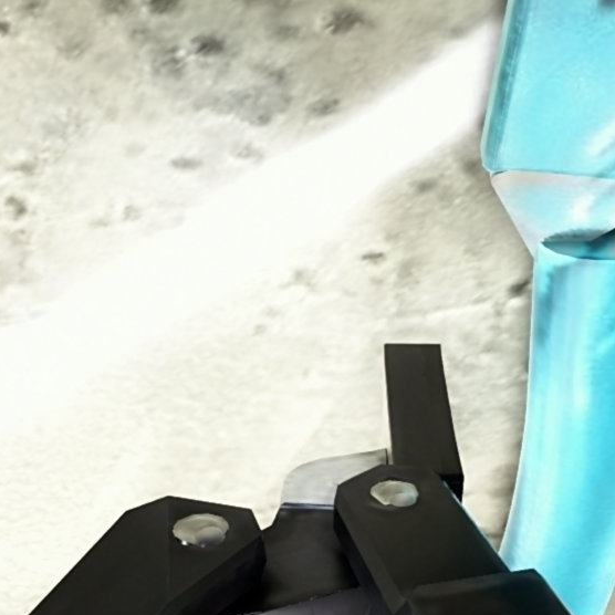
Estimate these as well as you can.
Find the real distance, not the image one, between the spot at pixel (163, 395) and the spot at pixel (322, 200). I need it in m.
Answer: 0.042m
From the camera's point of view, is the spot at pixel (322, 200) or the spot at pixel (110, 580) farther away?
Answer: The spot at pixel (322, 200)
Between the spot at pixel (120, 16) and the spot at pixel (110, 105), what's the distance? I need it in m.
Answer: 0.012m
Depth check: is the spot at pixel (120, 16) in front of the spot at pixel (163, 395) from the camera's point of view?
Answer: Yes
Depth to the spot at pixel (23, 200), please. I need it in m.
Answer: 0.175m
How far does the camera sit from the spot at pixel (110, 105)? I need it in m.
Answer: 0.166m
